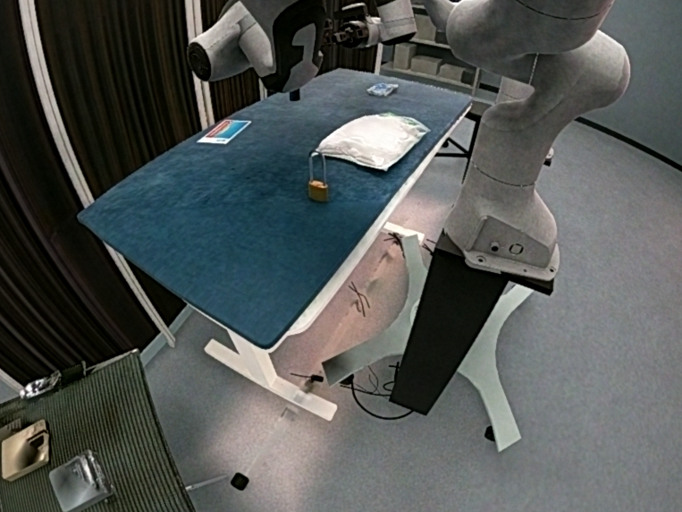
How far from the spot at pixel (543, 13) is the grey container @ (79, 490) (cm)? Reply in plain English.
My estimate is 97.8 centimeters.
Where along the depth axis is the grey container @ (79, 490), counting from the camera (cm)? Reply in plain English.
41.8 centimeters, roughly.
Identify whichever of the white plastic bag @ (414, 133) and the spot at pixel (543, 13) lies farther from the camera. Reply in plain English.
the white plastic bag @ (414, 133)
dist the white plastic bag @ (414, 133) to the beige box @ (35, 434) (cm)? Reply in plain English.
Best guess: 119.8 centimeters.
